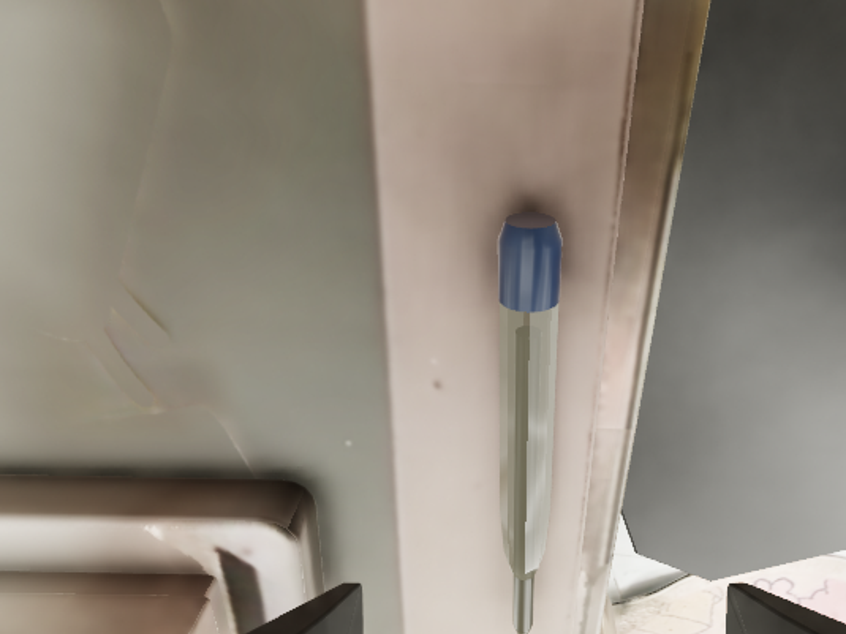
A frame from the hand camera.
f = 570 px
What depth does the camera see the spot at x=796, y=335 at? I need it in centimeters. Answer in JSON.

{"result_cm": 46.4}

would 7 cm of forward travel leave the gripper short of the spot at x=555, y=285
Answer in JSON.

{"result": false}

aligned with the spot at x=555, y=285 within 3 cm? Answer in JSON.

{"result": false}

How far does the spot at x=796, y=335 sit to either side of the jaws? I need it in centimeters. Answer in JSON. Use signs: + is right.

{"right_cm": 22.6}

